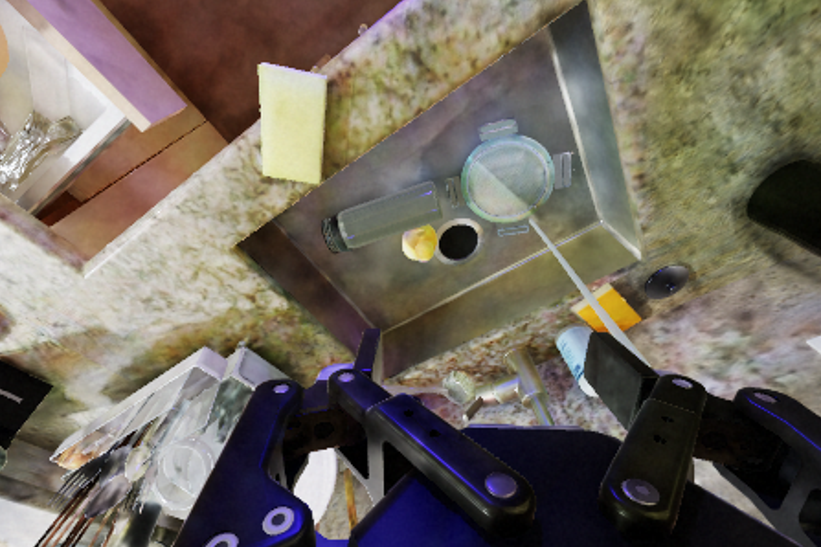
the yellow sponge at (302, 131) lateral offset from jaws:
left: 6 in
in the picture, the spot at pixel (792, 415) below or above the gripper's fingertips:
below
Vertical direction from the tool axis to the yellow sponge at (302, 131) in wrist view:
up
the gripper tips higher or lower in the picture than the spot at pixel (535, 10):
lower
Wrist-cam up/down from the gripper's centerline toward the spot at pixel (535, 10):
up
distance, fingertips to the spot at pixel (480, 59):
14 in
